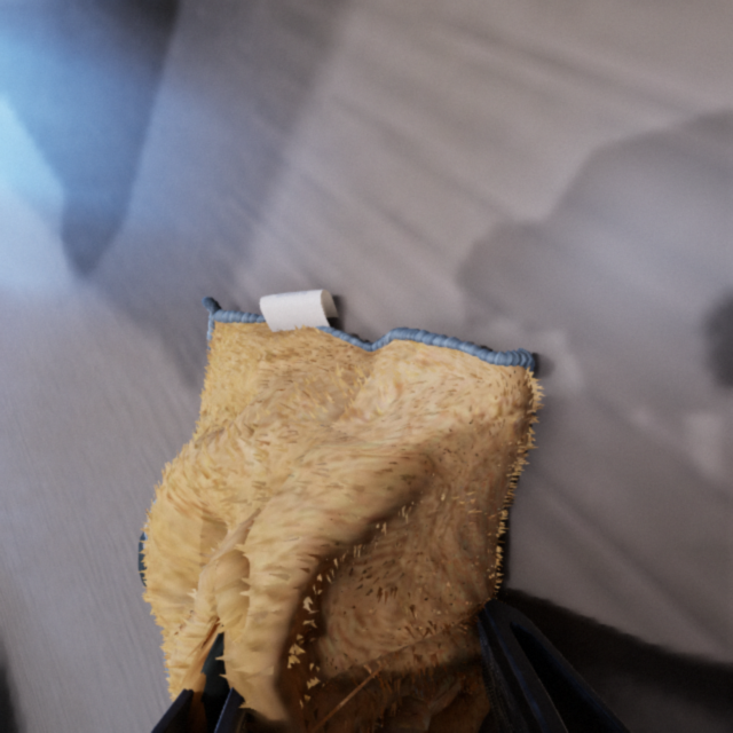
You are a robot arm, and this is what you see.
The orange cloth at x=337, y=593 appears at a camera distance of 7 cm.
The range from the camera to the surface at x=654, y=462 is 8 cm.
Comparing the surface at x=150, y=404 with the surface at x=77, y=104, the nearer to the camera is the surface at x=150, y=404.
